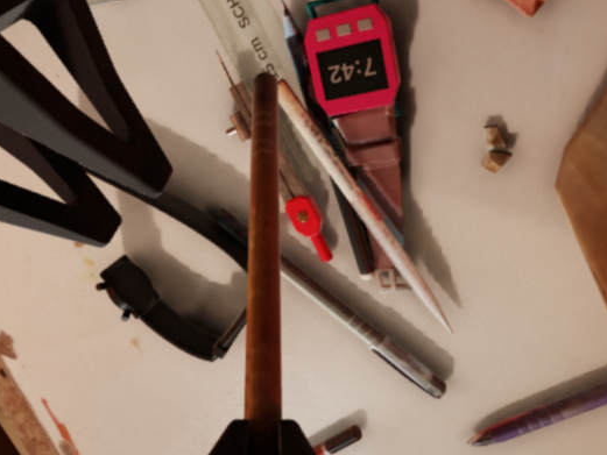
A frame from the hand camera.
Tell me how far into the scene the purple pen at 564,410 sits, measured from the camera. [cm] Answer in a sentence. The purple pen at 564,410 is at a depth of 29.8 cm.
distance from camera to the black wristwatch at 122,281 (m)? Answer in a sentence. The distance between the lens and the black wristwatch at 122,281 is 0.320 m.
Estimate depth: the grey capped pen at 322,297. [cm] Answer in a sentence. From the viewpoint of this photo, the grey capped pen at 322,297 is 30.8 cm away.
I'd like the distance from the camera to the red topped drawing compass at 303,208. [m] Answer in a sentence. The camera is separated from the red topped drawing compass at 303,208 by 0.294 m.
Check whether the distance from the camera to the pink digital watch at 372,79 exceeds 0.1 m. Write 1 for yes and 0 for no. 1
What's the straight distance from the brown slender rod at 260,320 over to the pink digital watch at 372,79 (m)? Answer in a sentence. The actual distance between the brown slender rod at 260,320 and the pink digital watch at 372,79 is close to 0.160 m.
